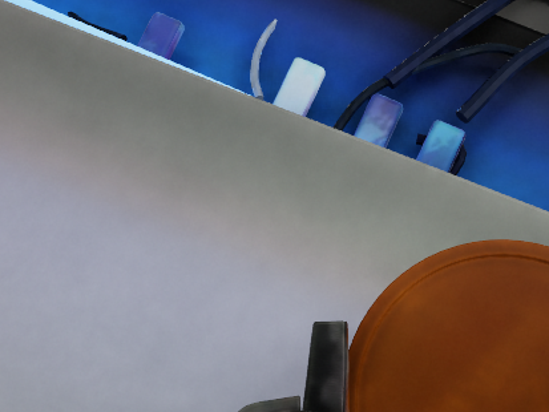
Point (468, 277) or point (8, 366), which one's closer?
Point (468, 277).

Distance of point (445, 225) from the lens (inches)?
9.3 inches.

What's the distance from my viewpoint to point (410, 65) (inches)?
11.0 inches.

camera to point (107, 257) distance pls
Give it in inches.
9.8 inches.

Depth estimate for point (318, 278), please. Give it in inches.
9.4 inches.

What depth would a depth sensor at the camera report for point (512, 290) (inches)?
6.4 inches.

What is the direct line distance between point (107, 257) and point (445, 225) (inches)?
4.1 inches.

